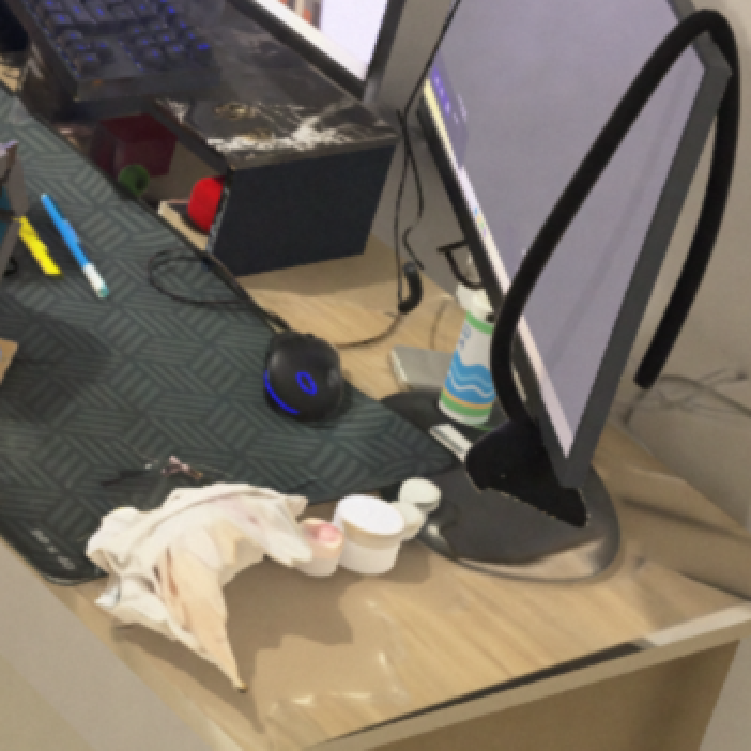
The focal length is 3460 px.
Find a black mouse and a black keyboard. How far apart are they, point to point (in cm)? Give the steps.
Black mouse: pixel (294, 369), depth ≈ 272.5 cm
Black keyboard: pixel (108, 48), depth ≈ 287.8 cm
Gap in the image plane ≈ 30.7 cm
Depth gap = 287.8 - 272.5 = 15.3 cm
Distance = sqrt(gap in the image plane^2 + depth gap^2) = sqrt(30.7^2 + 15.3^2) = 34.3 cm
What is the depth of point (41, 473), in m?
2.550
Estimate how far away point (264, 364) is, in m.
2.787
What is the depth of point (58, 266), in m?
2.838
